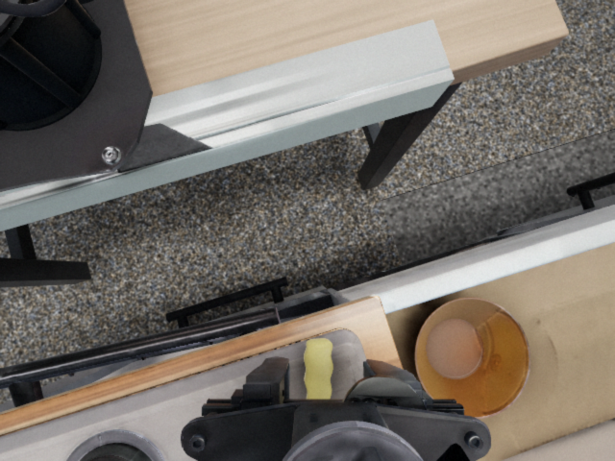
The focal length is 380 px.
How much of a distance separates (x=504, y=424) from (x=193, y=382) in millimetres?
251

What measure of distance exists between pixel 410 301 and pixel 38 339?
78.6cm

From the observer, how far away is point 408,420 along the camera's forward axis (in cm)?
12.8

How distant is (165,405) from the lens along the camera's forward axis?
8.13 inches

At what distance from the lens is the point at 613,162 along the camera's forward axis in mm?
778

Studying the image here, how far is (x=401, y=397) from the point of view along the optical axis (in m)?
0.136

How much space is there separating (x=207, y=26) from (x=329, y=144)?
0.550 meters

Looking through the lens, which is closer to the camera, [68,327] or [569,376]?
[569,376]

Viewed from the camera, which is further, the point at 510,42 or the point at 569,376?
the point at 569,376

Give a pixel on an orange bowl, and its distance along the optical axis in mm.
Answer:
[483,345], 310 mm

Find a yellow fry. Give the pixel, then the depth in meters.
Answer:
[319,384], 0.196 meters

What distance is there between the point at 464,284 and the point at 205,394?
0.535 feet

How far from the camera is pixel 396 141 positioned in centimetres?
48.5

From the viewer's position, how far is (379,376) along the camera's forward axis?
139 millimetres

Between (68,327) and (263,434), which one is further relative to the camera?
(68,327)

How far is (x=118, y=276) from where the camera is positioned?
0.753 m

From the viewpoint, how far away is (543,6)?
9.72 inches

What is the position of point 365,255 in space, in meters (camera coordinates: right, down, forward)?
(0.114, 0.050, 0.757)

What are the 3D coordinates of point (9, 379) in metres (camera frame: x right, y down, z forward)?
(-0.204, 0.102, 0.264)
